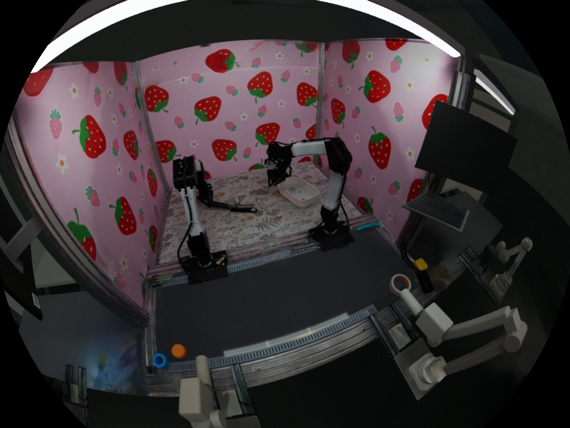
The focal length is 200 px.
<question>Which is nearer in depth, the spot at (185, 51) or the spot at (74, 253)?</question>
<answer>the spot at (74, 253)</answer>
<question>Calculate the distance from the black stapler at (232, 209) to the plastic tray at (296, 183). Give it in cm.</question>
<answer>45.0 centimeters</answer>
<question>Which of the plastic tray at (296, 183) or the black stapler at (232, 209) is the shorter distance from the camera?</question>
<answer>the black stapler</answer>
